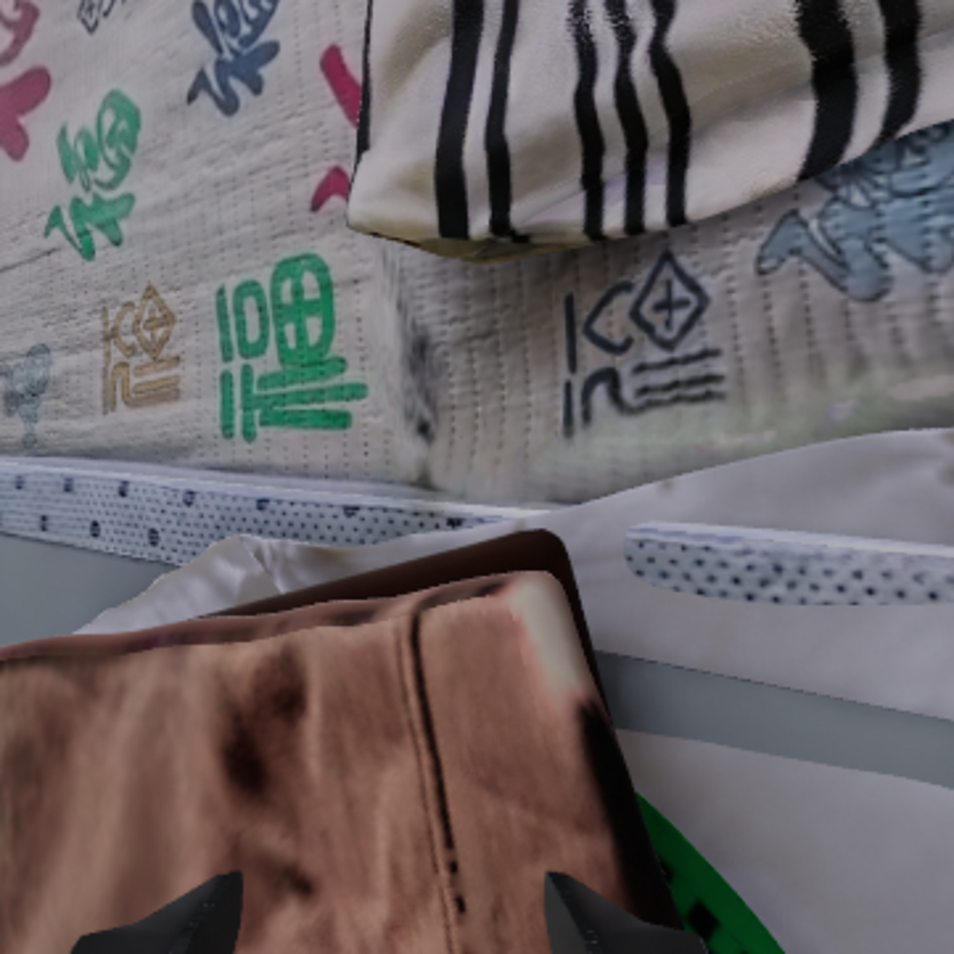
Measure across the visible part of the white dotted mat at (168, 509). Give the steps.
Real size ≈ 4.3 cm
Endpoints: (164, 562), (172, 478)
Size in pixels = sqrt((172 - 164)^2 + (562 - 478)^2) = 84 px
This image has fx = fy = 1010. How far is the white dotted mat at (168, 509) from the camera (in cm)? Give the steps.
Depth = focal length * real size / size in pixels = 1010 * 4.3 / 84 = 51.7 cm
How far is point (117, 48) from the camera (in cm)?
57.5
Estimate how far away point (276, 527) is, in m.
0.46
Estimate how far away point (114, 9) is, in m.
0.58
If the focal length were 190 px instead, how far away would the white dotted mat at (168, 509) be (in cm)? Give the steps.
Depth = focal length * real size / size in pixels = 190 * 4.3 / 84 = 9.7 cm
